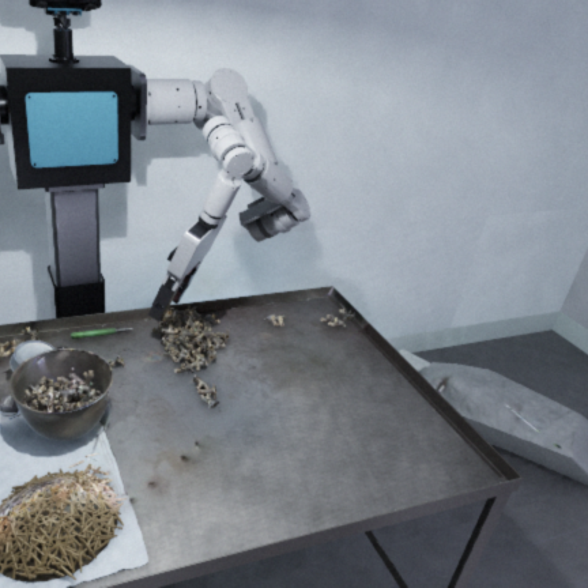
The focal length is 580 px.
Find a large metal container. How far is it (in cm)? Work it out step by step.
Position in the image: (25, 372)
Edges: (20, 414), (112, 368)
Size in pixels = √((112 - 20)² + (414 - 368)²) = 103 px
Actual size ≈ 19.9 cm
Depth = focal length × actual size / size in pixels = 580 × 19.9 / 103 = 112.1 cm
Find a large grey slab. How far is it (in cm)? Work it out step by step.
Position in the image: (519, 417)
Edges: (505, 449), (534, 390)
Size in pixels = √((534 - 505)² + (449 - 390)²) = 66 px
Actual size ≈ 24.4 cm
Depth = focal length × actual size / size in pixels = 580 × 24.4 / 66 = 214.4 cm
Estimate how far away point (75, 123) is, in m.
1.384
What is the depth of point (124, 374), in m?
1.376
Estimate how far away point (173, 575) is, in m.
0.928
